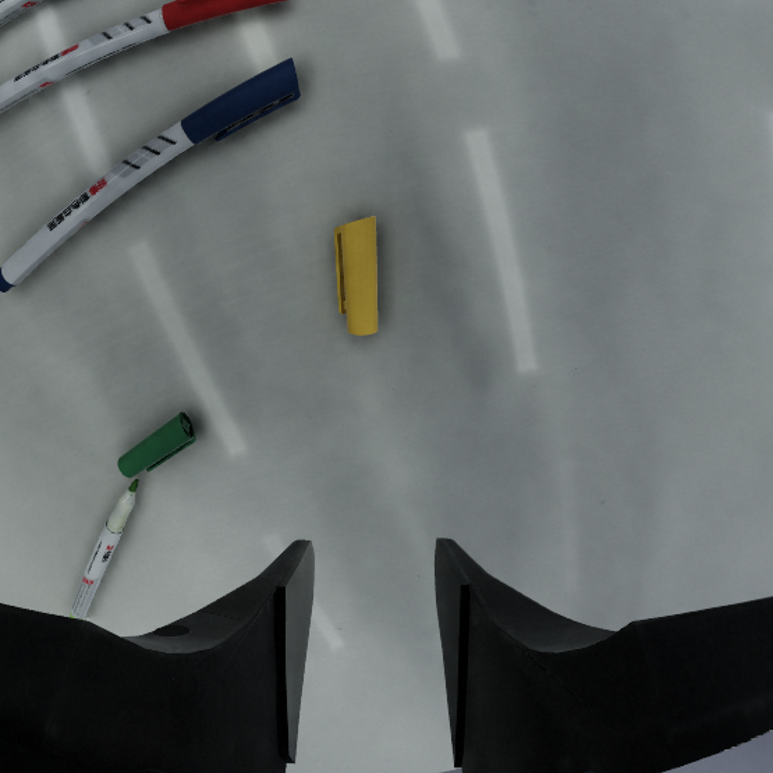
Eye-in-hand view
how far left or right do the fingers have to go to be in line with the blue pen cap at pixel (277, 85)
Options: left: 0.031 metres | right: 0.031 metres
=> left: 0.031 metres
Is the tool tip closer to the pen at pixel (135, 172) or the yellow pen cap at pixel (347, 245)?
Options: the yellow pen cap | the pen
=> the yellow pen cap
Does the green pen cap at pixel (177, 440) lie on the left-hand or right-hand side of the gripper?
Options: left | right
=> left
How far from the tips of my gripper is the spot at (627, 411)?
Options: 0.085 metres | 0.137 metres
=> 0.137 metres
